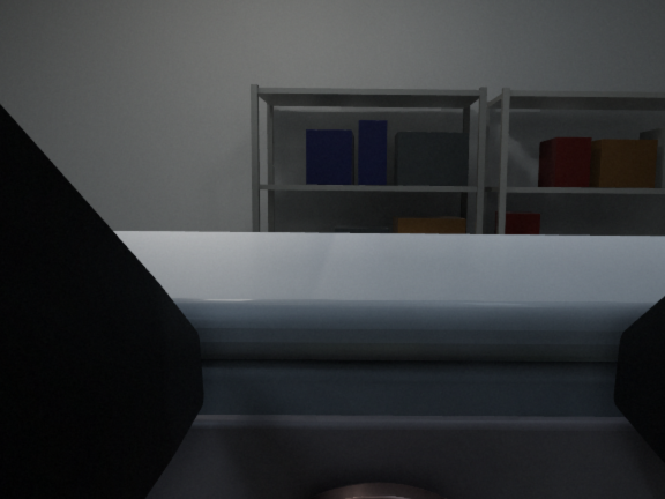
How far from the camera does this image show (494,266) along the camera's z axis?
5.32 inches

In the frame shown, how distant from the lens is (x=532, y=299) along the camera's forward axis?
9.5 centimetres

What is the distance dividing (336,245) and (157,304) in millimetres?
115

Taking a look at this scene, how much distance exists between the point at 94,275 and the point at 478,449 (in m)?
0.067

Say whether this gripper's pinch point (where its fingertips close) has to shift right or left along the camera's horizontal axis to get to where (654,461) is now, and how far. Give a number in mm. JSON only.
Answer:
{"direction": "right", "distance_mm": 42}

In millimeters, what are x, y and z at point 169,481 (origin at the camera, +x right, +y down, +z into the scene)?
(-27, 39, 96)

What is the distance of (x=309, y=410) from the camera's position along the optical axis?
0.315 ft

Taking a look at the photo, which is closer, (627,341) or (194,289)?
(627,341)

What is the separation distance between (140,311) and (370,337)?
0.039 m

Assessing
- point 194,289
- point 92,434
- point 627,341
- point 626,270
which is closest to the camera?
point 92,434

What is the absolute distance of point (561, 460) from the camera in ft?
0.300

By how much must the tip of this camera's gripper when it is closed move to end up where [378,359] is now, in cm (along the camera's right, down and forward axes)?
(-0.4, 0.1, 0.9)

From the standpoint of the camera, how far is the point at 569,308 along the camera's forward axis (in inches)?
3.57

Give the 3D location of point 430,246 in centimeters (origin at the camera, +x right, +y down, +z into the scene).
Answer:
(3.2, -0.1, 17.9)

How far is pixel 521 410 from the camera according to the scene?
0.094m

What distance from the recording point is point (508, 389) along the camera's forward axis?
94 mm

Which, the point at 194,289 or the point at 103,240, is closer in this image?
the point at 103,240

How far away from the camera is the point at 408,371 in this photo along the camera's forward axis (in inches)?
3.73

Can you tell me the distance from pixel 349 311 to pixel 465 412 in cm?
2.7

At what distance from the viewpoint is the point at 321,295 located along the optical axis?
0.099 m

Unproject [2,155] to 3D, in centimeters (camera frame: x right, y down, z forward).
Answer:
(-2.4, -0.7, 4.3)

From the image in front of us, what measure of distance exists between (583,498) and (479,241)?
113 millimetres

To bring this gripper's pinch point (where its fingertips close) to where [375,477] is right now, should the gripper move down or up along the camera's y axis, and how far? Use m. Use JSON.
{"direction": "down", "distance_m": 0.021}

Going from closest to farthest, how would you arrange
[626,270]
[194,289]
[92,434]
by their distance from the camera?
[92,434] → [194,289] → [626,270]

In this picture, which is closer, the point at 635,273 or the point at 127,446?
the point at 127,446

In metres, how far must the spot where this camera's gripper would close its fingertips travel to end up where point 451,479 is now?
0.024
